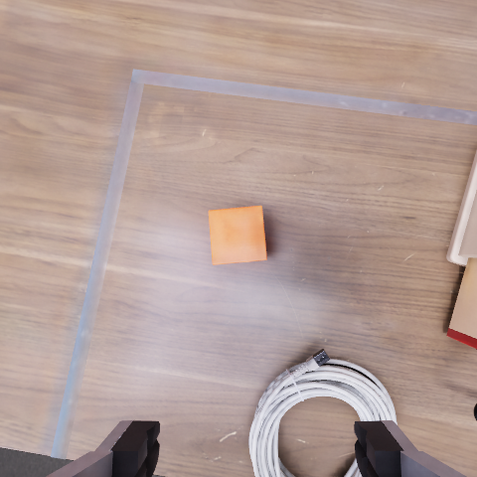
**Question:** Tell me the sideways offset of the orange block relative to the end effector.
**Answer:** left 1.1 centimetres

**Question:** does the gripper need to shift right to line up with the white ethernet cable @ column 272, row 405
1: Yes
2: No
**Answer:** 1: Yes

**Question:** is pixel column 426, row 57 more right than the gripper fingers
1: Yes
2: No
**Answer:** 1: Yes

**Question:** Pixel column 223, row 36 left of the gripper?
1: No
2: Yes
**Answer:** 2: Yes

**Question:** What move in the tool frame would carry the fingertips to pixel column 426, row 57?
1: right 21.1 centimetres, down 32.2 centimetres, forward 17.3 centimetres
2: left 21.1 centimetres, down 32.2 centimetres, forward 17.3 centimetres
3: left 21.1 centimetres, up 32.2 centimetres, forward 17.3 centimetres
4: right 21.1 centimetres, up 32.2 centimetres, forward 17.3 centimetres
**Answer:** 4: right 21.1 centimetres, up 32.2 centimetres, forward 17.3 centimetres

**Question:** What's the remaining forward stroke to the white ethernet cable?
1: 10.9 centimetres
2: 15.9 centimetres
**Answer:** 2: 15.9 centimetres

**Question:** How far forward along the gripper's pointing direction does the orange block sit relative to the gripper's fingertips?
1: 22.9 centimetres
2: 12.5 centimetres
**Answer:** 2: 12.5 centimetres

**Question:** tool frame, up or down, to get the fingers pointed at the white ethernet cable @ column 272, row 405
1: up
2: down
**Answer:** 2: down

